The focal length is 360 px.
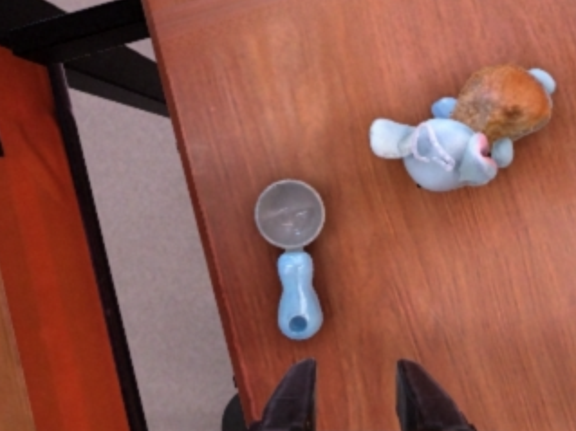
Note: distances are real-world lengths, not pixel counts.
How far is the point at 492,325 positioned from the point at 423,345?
39 mm

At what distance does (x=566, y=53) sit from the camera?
16.6 centimetres

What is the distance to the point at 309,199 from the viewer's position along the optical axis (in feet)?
0.651

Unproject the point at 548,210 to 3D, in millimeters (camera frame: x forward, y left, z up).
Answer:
(179, -144, 4)

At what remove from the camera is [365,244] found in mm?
201

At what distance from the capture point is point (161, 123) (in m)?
0.886

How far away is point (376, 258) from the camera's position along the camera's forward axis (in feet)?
0.658

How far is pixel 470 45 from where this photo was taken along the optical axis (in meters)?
0.175

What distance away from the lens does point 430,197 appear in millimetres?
190

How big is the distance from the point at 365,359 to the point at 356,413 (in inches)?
1.19

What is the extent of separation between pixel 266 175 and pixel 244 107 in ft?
0.136

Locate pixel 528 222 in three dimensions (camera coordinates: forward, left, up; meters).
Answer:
(0.182, -0.134, -0.003)

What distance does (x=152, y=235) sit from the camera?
92.3 cm

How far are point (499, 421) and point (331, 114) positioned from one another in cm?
19.2

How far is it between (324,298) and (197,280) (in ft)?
2.440

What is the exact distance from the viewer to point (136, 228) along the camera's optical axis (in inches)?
36.56

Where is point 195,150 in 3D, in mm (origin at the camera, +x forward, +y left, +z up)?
(214, 50, 40)

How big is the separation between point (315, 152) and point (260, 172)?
0.109ft
